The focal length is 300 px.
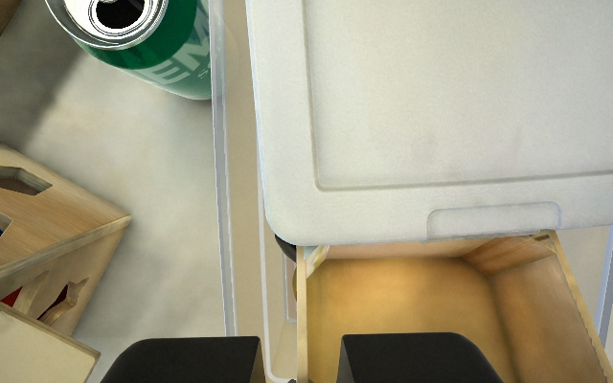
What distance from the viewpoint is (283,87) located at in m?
0.125

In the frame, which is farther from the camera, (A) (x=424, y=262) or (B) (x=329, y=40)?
(A) (x=424, y=262)

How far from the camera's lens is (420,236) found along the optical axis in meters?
0.133

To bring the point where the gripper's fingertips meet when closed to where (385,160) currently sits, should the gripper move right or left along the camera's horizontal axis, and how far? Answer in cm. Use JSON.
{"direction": "right", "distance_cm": 3.7}

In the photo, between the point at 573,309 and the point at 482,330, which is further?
the point at 482,330

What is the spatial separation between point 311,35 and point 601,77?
0.129 m

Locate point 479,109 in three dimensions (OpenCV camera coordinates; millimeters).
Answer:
(75, -36, 132)

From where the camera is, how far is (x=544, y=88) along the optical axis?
0.436ft

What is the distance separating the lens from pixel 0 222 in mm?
186

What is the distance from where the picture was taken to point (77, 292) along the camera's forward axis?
0.251 m

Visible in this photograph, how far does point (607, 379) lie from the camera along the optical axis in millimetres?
124

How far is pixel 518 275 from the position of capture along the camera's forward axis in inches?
6.82

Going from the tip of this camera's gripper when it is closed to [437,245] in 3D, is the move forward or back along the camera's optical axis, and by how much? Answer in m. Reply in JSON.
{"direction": "forward", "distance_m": 0.042}

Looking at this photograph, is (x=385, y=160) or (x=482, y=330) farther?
(x=482, y=330)

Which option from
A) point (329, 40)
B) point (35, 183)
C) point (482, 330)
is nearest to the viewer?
point (329, 40)

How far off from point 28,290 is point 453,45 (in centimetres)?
27.8

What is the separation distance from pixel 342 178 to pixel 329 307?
9.7 cm

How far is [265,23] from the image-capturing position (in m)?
0.122

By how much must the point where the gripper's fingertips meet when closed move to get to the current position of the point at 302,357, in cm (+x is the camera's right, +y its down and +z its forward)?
(0.1, -2.1, -1.3)

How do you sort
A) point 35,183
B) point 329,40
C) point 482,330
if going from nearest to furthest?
point 329,40 < point 482,330 < point 35,183

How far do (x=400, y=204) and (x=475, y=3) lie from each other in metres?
0.090

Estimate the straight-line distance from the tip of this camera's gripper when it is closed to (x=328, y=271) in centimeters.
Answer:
7.3

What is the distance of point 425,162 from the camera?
13.3cm

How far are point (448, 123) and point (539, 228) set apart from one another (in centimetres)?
6.4

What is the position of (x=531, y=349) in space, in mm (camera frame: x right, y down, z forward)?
(121, 85, 164)

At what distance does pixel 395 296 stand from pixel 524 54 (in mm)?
146

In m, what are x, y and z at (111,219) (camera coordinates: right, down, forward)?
(-0.156, 0.023, 0.243)
